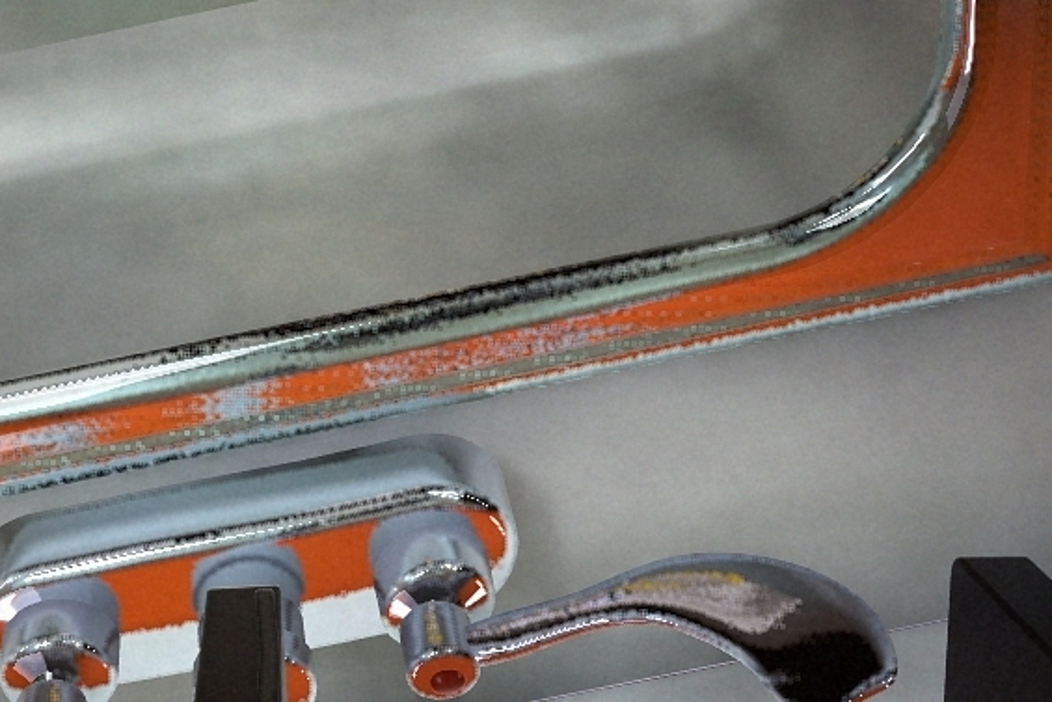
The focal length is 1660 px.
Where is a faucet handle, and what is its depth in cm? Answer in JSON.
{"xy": [799, 650], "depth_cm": 38.0}
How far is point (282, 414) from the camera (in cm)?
44.7
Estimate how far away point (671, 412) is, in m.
0.462
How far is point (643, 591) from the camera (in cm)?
40.9
